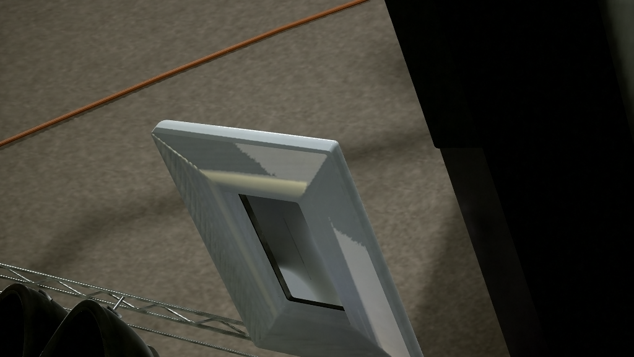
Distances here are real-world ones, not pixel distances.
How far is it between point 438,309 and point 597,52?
1982 mm

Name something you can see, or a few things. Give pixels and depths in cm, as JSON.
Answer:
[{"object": "wire shelf rack", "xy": [108, 292], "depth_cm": 171.8}, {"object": "light switch", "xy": [309, 176], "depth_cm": 61.4}]

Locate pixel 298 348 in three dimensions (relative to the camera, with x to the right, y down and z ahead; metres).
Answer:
(-0.008, 0.070, 0.703)

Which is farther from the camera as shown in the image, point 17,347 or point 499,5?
point 17,347

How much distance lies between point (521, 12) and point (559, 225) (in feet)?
0.243

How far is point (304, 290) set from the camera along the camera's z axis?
0.681 metres

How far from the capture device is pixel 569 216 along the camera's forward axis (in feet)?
1.476

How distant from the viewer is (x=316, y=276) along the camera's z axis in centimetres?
66.9

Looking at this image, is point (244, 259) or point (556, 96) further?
point (244, 259)

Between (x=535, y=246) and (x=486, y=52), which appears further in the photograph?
(x=535, y=246)

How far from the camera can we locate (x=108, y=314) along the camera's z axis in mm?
1538

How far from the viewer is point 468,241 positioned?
2461 millimetres

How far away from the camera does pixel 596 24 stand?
0.409 meters

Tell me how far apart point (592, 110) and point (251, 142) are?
221 mm

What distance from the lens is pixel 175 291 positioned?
8.456ft

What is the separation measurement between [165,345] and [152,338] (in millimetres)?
30

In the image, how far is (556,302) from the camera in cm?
48.0

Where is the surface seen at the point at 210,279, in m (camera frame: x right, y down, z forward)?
(-0.162, 0.152, 2.574)
